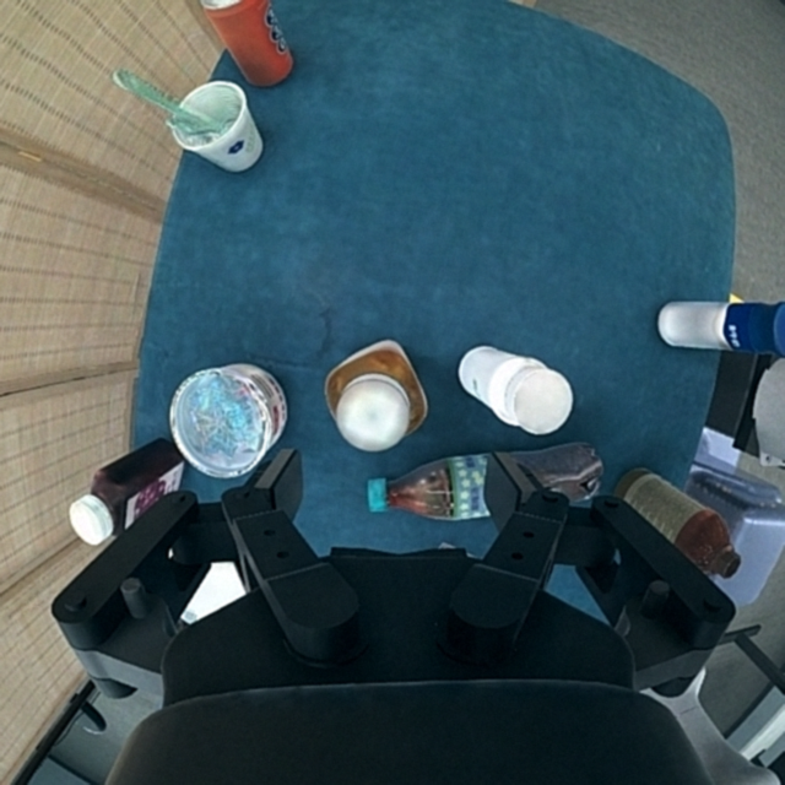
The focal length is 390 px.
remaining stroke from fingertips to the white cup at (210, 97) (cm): 18.1
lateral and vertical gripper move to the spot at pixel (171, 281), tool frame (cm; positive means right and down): [-24.0, -10.3]
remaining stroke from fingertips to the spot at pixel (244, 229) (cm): 24.6
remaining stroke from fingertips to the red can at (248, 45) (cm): 17.2
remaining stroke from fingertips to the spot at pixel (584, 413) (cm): 23.6
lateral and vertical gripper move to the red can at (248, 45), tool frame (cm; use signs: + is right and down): [-13.6, -33.2]
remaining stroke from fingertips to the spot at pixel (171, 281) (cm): 24.5
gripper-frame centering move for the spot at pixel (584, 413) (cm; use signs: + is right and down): [21.3, 4.4]
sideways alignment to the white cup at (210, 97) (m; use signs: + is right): -0.172
